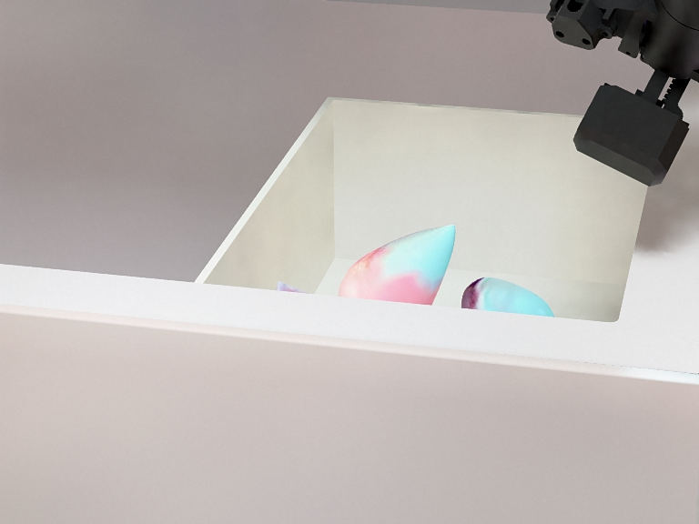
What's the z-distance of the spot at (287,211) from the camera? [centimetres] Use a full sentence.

Looking through the camera, the spot at (287,211) is about 140 cm away.

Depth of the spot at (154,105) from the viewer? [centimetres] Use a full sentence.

The image puts the spot at (154,105) at a depth of 182 cm.

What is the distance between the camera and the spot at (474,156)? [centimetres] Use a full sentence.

Along the camera's viewing axis, the spot at (474,156) is 151 cm out.

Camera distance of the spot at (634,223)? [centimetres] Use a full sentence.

Seen from the camera, the spot at (634,223) lies at a depth of 150 cm.

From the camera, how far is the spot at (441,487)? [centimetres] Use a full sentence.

The spot at (441,487) appears at a camera distance of 111 cm.

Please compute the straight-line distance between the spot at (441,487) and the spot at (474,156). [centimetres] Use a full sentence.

The spot at (474,156) lies at a distance from the spot at (441,487) of about 46 cm.

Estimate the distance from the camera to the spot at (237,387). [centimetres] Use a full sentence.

The spot at (237,387) lies at roughly 111 cm from the camera.

